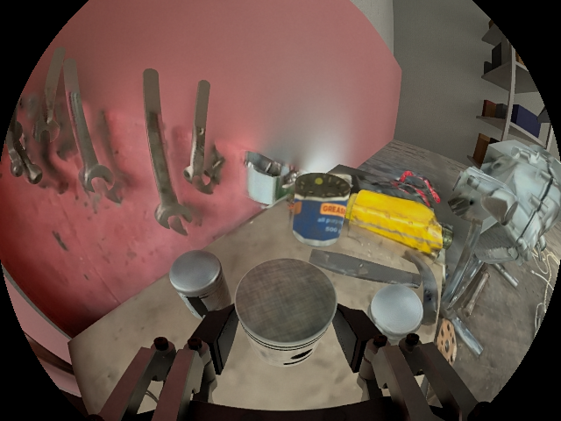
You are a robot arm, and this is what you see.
**The yellow oil bottle @ [376, 223], relative to the gripper: left side or right side? Return JSON.**
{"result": "right"}

**The blue grease can @ [318, 225], relative to the gripper: left side or right side? Return JSON.**
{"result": "right"}

**how far ahead of the gripper tips is the blue grease can @ [318, 225] along its axis
Answer in cm. Roughly is fine. Return JSON.**
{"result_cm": 16}

**What's the along-axis gap between the gripper tips and the yellow oil bottle @ [376, 223] (cm)? Roughly is fine. Return JSON.**
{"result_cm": 19}

